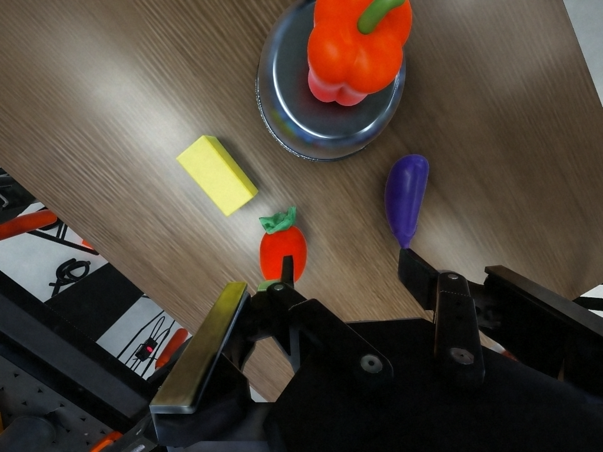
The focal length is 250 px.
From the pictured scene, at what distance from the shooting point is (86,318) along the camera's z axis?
0.342m

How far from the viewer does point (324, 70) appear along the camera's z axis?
113 millimetres

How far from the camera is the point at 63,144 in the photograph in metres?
0.216

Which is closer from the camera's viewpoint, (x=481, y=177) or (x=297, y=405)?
(x=297, y=405)

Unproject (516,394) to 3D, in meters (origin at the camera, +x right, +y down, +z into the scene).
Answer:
(0.055, 0.043, 0.064)

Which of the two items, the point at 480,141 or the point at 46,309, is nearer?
the point at 480,141

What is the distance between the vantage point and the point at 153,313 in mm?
1069

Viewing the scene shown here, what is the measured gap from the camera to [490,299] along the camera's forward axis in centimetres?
11.0

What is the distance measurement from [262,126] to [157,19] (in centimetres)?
10.9

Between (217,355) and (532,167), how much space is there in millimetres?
302

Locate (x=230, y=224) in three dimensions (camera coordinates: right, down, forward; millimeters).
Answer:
(-68, -1, 241)

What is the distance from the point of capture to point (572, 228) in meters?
0.252

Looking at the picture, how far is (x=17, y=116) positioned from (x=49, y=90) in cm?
3.7

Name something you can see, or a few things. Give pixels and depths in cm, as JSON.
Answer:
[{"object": "yellow block", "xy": [204, 165], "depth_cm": 19.5}, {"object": "orange red bell pepper", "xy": [379, 30], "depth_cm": 10.6}, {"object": "purple eggplant", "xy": [398, 202], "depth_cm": 21.1}]

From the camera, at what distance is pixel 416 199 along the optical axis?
8.17 inches

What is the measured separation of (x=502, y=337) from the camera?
11.0 centimetres

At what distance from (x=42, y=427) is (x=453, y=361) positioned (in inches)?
15.27

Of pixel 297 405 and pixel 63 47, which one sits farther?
pixel 63 47
